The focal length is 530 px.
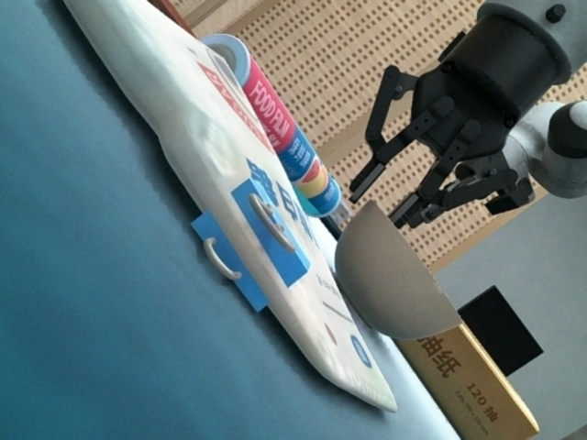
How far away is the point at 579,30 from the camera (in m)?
0.364

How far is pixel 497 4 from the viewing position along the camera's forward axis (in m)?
0.380

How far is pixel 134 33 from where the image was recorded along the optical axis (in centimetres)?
16.3

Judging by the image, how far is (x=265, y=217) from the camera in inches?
5.09

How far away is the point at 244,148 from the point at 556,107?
2.966 feet

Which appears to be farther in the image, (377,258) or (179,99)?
(377,258)

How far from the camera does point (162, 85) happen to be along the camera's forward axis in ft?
0.535

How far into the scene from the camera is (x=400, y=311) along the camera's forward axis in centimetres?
37.0

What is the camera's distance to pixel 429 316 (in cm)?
37.1

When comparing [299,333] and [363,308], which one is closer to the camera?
[299,333]

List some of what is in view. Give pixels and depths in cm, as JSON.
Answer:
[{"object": "blue binder clip", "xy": [267, 225], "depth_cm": 12.9}, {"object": "beige bowl", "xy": [373, 288], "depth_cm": 37.3}, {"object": "white food bag", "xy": [152, 66], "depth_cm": 16.2}]

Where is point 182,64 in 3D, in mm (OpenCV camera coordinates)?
(-37, -52, 176)

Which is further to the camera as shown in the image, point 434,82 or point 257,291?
point 434,82

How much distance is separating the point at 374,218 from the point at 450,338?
0.677 feet

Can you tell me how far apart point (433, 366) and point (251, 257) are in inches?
16.68

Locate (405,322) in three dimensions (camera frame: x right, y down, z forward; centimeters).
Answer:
(8.0, 7.3, 37.5)

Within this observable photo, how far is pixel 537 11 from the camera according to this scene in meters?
0.363

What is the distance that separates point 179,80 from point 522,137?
859 millimetres
